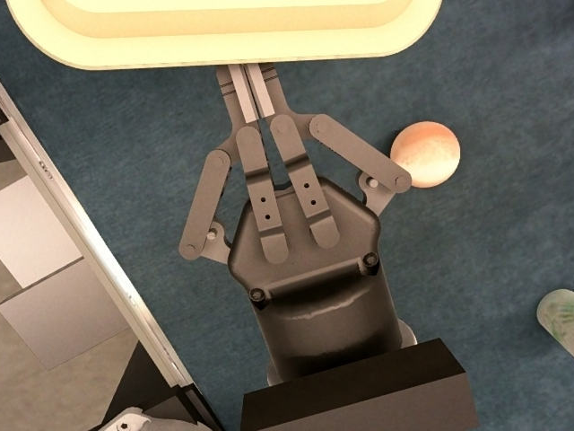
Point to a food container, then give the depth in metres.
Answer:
(316,58), 0.187 metres

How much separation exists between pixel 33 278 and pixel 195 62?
3.410ft

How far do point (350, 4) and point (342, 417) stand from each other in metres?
0.167

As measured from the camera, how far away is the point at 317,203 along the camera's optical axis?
0.658 feet

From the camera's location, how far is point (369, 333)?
200mm

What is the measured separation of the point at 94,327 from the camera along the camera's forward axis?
1.560 feet

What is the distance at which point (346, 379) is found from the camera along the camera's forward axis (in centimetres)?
17.2

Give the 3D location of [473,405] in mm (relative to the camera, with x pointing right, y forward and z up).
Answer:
(71, 159, -72)

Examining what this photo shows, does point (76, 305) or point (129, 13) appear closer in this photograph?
point (129, 13)

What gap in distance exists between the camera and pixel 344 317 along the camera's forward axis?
0.636 ft

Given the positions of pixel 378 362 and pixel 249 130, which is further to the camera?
pixel 249 130

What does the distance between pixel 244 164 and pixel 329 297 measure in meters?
0.076

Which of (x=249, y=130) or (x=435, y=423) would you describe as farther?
(x=249, y=130)

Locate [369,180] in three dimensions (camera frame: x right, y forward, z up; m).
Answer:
(0.041, 0.205, 0.017)

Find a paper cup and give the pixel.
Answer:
(563, 320)

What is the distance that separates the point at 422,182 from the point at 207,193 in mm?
257

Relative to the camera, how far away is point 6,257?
3.207 feet

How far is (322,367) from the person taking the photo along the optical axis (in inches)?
7.85

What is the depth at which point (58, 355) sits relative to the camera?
0.480 metres

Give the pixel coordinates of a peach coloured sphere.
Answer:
[416, 150]
